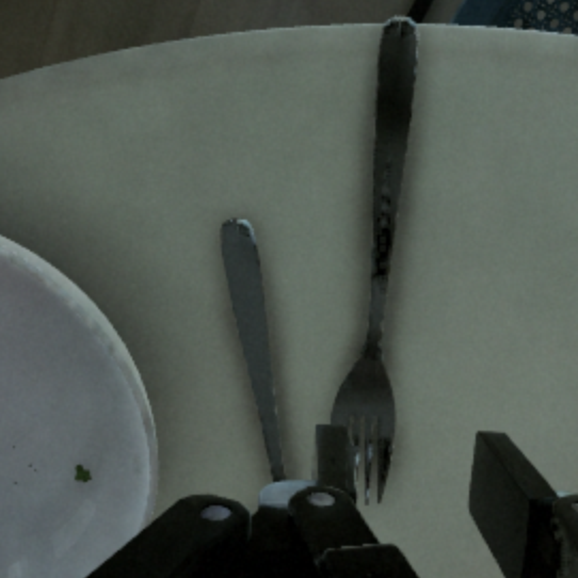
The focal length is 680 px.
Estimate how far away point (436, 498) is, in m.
0.312
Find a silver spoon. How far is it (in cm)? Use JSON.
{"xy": [254, 316], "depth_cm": 27.1}
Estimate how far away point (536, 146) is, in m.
0.253
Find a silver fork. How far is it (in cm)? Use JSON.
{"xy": [397, 41], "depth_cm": 23.6}
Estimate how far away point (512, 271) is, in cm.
27.1
